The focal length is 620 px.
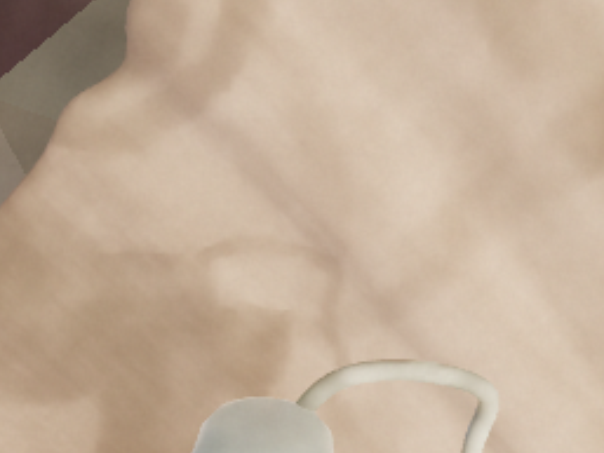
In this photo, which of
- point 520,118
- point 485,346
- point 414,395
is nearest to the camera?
point 520,118

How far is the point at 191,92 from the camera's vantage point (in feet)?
0.62

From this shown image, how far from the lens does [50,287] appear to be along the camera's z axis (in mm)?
228

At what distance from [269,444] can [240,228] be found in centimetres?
10.9

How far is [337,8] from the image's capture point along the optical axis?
0.18m

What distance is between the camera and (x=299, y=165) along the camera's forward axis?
0.19m

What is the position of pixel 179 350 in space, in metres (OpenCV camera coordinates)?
(-0.047, 0.047, 0.227)

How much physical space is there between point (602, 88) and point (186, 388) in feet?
0.55

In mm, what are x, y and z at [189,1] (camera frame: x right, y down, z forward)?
(-32, -62, 178)

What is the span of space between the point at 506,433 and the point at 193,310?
0.382ft

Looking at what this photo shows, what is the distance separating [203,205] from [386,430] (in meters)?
0.11

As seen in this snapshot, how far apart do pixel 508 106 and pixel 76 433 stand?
0.21 metres

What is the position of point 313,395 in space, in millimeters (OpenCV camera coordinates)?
(2, 35, 123)

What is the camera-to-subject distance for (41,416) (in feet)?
0.82

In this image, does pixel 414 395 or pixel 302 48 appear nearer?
pixel 302 48

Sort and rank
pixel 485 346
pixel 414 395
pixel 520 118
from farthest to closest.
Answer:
pixel 414 395 > pixel 485 346 > pixel 520 118

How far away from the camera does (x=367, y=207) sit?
189 mm

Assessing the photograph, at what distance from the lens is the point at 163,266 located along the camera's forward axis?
21.3 cm

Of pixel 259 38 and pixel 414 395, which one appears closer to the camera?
pixel 259 38

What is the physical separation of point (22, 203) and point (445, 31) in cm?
15.1

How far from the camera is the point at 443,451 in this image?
0.22m

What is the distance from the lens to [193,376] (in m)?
0.23
